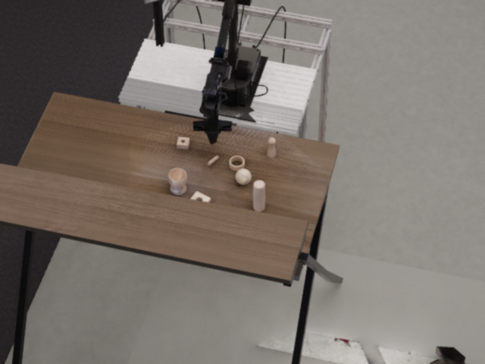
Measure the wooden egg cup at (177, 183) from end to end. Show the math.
Real size ~ 7.0 cm
Edges: (177, 167), (177, 194)
Apparent size = 194 - 167 = 27 px
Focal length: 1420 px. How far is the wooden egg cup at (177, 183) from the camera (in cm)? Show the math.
Depth = focal length * real size / apparent size = 1420 * 7.0 / 27 = 368.1 cm
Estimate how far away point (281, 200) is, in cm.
362.8
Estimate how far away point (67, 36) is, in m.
5.073
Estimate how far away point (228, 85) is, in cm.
379.2
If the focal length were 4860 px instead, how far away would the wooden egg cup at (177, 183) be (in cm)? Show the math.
Depth = focal length * real size / apparent size = 4860 * 7.0 / 27 = 1260.0 cm
